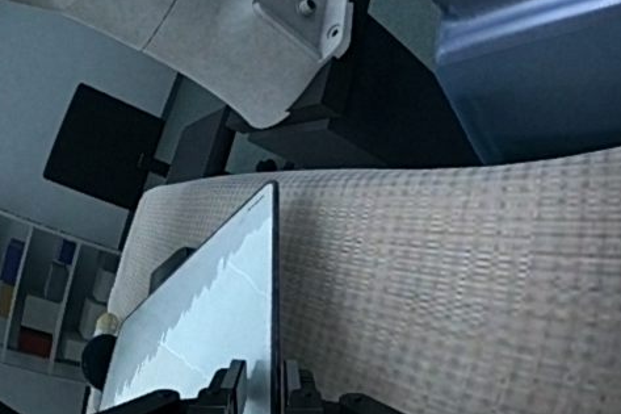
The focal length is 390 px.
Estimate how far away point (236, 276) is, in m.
0.254
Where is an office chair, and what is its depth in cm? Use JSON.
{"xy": [99, 126], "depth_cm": 150.5}
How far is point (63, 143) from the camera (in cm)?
140.9
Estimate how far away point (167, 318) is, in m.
0.313
